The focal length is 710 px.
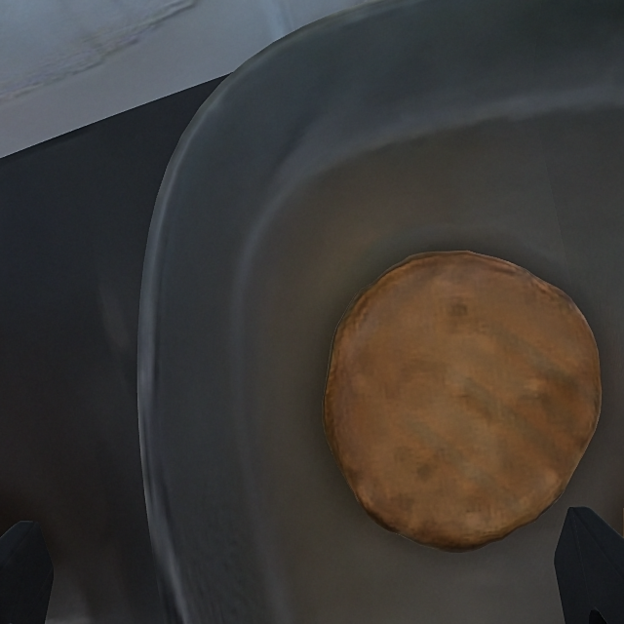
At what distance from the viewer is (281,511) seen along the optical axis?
0.21 metres

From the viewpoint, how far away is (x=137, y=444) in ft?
0.83

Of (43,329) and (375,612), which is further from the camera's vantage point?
(43,329)

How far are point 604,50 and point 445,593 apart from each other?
169mm

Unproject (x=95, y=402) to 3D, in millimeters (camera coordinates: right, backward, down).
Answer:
(-79, -259, 33)

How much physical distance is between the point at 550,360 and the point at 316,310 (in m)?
0.07

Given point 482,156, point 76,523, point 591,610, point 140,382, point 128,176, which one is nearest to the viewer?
point 591,610

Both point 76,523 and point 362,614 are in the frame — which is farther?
point 76,523

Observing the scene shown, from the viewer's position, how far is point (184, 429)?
194 millimetres

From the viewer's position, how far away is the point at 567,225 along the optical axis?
219 millimetres

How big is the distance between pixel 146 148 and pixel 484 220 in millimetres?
135

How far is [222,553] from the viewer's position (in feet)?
0.64

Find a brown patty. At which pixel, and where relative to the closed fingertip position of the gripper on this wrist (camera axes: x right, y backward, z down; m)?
(501, 383), offset (0.054, -0.081, -0.017)

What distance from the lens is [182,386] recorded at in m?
0.20

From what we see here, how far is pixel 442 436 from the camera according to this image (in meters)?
0.20

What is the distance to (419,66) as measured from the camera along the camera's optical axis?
8.52 inches

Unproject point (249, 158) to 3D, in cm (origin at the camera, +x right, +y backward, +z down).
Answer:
(-1.9, -21.7, -4.7)

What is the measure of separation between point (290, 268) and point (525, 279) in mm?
72
